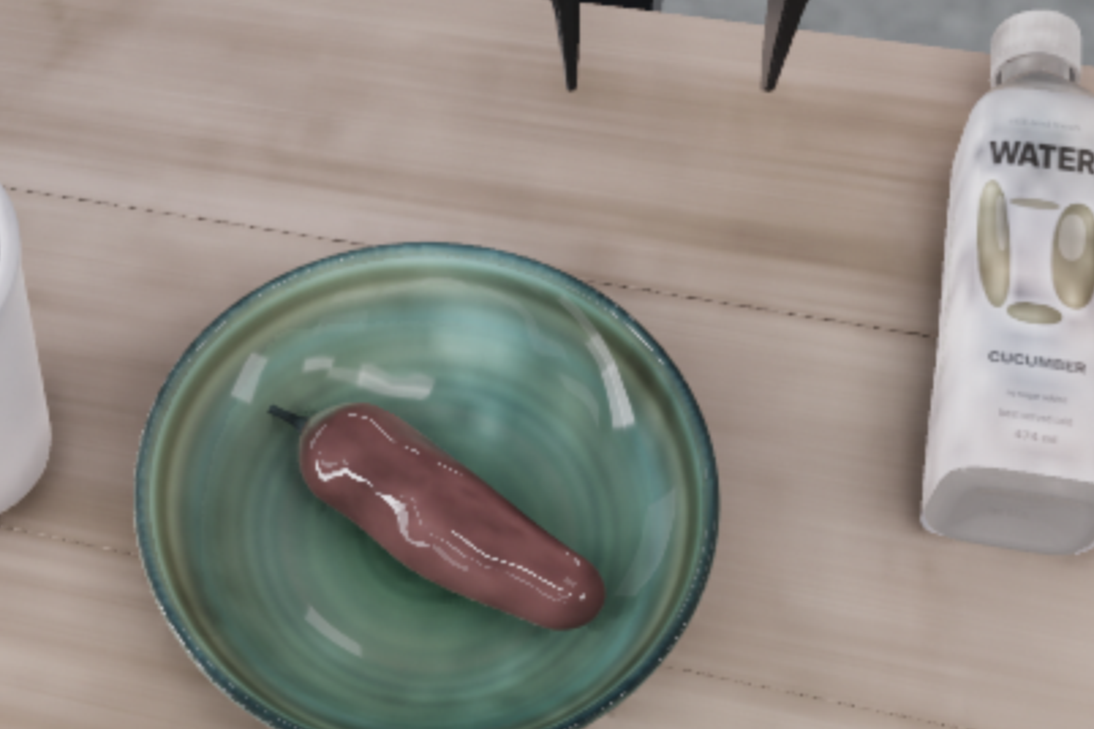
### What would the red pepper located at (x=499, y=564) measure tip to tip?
Approximately 12.3 cm

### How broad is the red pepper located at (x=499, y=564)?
Approximately 4.0 cm

